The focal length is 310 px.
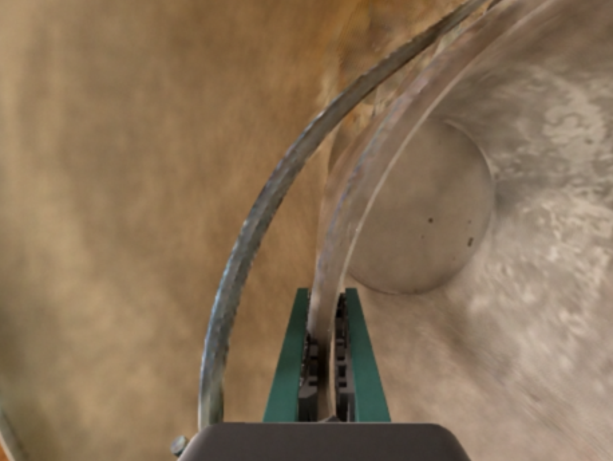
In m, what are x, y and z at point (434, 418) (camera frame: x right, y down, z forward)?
(0.073, 0.107, 0.166)

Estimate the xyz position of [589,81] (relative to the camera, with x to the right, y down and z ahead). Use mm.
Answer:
(156, -81, 162)

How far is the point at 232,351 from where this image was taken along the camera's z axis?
14.9 cm

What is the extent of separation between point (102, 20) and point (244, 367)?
5.45 inches

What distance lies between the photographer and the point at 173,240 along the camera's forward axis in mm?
128

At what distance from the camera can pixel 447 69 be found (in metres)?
0.068

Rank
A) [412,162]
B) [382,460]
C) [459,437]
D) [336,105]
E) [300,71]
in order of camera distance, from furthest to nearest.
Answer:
[412,162], [300,71], [459,437], [336,105], [382,460]

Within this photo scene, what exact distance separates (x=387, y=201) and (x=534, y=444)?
177mm

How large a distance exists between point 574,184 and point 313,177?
0.652ft

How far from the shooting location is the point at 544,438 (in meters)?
0.159

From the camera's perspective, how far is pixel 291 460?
0.072 ft

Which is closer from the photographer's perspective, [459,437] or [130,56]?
[130,56]

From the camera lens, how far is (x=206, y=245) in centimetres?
14.9

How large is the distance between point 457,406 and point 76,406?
18.7 centimetres

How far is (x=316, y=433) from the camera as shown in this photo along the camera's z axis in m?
0.025

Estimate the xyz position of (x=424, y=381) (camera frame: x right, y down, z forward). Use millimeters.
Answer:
(77, 97, 190)

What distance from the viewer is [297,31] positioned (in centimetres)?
17.6

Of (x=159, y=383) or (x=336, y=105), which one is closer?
(x=336, y=105)

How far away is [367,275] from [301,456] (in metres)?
0.246

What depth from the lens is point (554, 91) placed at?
0.177 m

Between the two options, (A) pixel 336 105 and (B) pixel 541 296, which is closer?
(A) pixel 336 105

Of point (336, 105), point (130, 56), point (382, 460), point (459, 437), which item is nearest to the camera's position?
point (382, 460)

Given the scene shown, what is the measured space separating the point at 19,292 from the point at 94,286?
1.9cm
